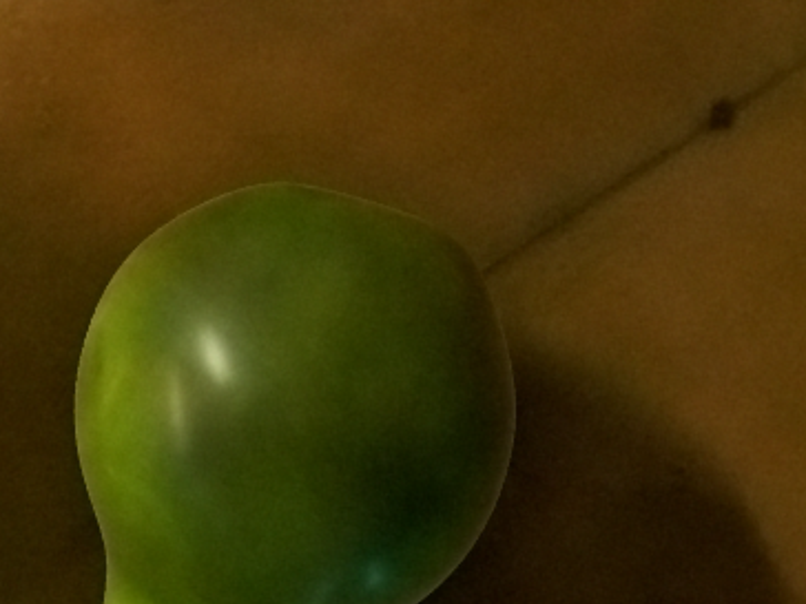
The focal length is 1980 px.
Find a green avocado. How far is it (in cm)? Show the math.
Pixel: (282, 383)
Edge pixels: (93, 511), (506, 472)
Size in pixels = √((506 − 93)² + (511 − 472)²) = 415 px
True size ≈ 5.8 cm
Depth = focal length × true size / size in pixels = 1980 × 5.8 / 415 = 27.7 cm
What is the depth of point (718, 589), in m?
0.32
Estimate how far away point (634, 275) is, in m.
0.32
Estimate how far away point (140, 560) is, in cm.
28.1
